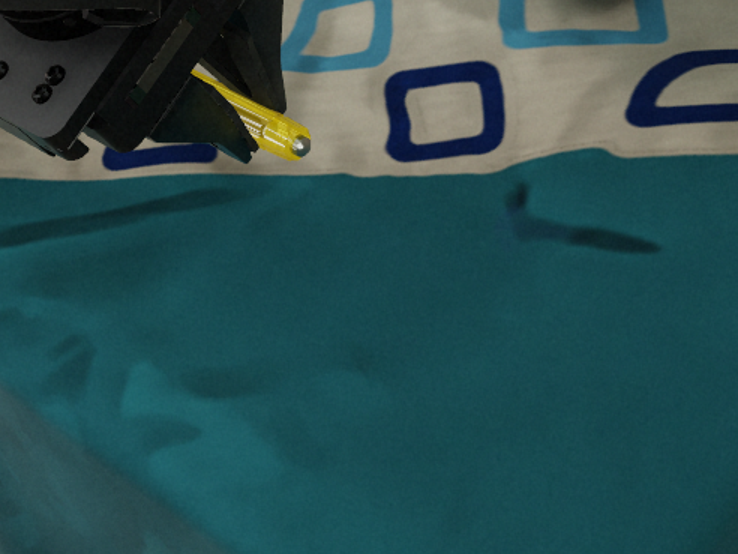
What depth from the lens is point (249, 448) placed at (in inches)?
21.84

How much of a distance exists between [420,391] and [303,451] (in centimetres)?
3.9

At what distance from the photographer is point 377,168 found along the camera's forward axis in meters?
0.614

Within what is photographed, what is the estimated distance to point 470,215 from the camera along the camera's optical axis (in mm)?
591

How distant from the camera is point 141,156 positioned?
0.640 meters

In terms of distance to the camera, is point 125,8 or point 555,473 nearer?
point 125,8

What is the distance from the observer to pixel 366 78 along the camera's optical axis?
2.109 feet

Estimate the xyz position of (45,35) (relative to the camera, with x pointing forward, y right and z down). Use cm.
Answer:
(49.4, -8.6, -6.4)

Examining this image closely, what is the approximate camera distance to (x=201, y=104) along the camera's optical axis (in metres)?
0.519

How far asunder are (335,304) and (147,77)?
0.118 m

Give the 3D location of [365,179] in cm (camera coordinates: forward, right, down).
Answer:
(61.2, -0.1, -3.2)

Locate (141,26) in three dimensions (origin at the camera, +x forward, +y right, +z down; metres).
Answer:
(0.487, -0.060, -0.066)

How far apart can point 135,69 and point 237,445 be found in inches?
4.98

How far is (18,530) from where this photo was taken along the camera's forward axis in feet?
2.277

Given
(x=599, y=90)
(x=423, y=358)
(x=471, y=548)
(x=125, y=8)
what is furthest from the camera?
(x=599, y=90)

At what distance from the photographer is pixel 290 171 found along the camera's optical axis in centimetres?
62.2

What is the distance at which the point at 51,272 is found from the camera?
2.015ft

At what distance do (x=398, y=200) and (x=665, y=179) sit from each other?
87mm

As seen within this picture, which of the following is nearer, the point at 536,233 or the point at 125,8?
the point at 125,8

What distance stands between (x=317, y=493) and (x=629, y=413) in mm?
93

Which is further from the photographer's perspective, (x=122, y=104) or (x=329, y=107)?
(x=329, y=107)

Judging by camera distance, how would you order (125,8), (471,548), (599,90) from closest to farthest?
(125,8)
(471,548)
(599,90)

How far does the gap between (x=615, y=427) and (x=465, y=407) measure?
0.045 metres
